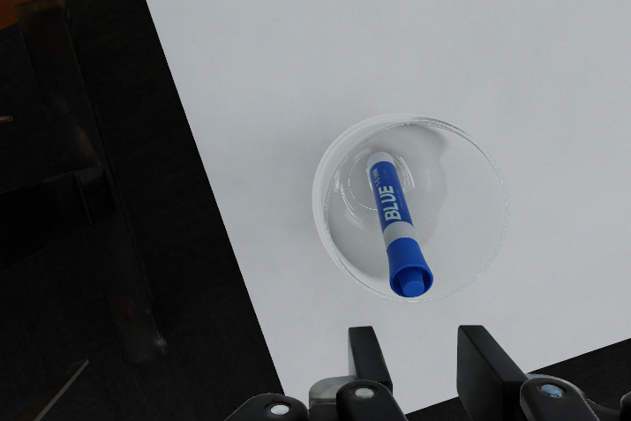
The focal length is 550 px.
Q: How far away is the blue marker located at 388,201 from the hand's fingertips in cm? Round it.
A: 13
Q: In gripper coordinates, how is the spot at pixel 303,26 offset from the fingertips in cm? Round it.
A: left: 3, up: 12 and forward: 20
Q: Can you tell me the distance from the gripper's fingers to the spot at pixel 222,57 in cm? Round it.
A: 24
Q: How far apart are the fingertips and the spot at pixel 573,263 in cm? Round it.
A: 25
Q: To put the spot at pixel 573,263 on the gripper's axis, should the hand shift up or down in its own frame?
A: down
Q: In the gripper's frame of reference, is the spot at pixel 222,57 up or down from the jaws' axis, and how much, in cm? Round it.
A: up: 10
